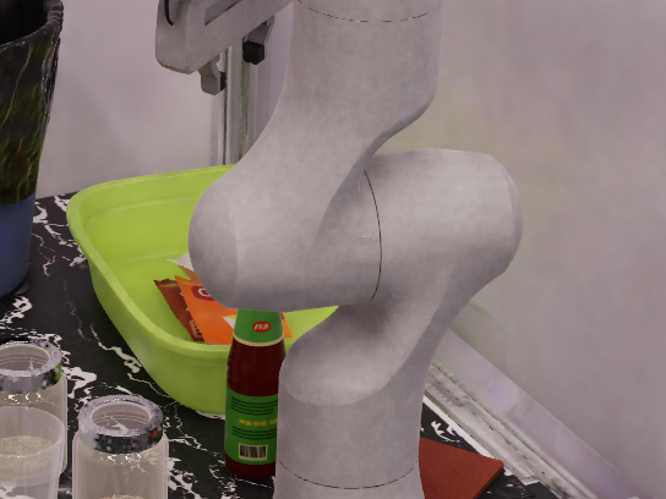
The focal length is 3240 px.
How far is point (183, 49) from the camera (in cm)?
281.1
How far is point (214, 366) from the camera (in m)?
2.82
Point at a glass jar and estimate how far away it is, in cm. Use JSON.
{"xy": [107, 487], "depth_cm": 262.9}
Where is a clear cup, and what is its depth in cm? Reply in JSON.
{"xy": [18, 477], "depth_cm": 262.0}
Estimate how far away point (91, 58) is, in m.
3.24
